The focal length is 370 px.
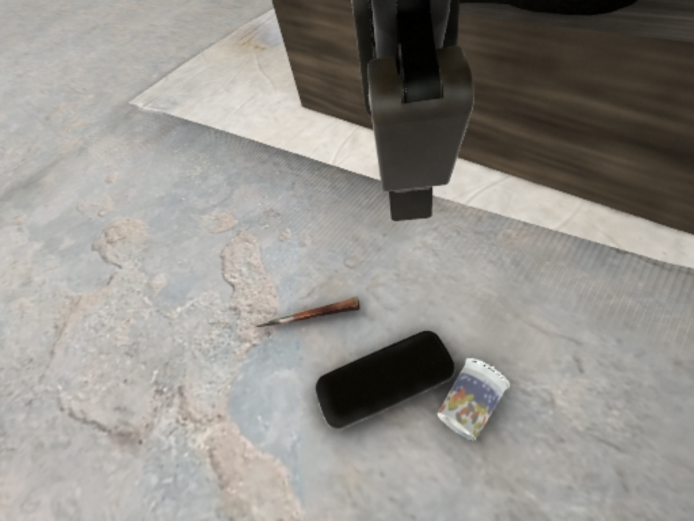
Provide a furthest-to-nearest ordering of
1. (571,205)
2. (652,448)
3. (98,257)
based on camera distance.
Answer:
(98,257), (571,205), (652,448)

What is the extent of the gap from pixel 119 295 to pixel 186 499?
240mm

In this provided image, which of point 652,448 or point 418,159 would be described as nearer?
point 418,159

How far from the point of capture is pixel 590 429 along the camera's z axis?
0.890 feet

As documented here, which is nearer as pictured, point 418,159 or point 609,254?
point 418,159

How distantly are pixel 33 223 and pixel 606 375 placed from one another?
713mm

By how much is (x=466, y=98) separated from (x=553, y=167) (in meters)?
0.354

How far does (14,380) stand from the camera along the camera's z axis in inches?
14.79

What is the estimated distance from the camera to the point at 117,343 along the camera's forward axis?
38.4 cm

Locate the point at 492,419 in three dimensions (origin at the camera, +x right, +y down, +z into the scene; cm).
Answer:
(11.1, 12.1, 28.6)

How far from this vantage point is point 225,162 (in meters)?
0.547

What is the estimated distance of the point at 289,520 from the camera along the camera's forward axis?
0.267 meters

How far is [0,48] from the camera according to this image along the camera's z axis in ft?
3.492

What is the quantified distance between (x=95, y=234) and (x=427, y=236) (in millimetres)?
432

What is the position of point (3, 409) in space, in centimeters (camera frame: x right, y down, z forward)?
(-32.9, 14.2, 35.9)

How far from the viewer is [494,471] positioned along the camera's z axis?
0.872ft

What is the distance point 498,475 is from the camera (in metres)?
0.264
